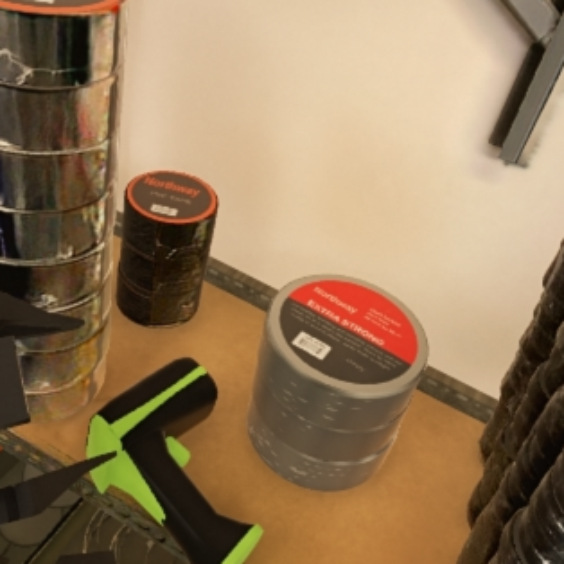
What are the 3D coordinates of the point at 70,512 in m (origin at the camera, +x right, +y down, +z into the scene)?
(-0.322, 0.351, 1.062)

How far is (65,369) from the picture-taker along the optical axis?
2.034 ft

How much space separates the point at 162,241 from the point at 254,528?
289mm

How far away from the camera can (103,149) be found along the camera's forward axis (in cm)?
50.7

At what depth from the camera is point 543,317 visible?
594 mm

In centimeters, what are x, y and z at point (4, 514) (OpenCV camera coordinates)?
(-16.1, 13.5, 40.5)

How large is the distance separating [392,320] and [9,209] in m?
0.344

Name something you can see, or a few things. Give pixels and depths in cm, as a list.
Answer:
- grey duct tape roll (352, 381): 57.5 cm

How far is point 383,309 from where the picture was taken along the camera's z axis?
2.135ft

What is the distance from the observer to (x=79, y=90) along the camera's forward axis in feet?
1.497

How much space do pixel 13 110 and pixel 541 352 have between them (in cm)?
46.5

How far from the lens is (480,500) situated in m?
0.649

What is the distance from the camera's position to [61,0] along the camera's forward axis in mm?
432

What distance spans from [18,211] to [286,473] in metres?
0.343

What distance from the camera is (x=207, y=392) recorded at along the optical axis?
650 mm
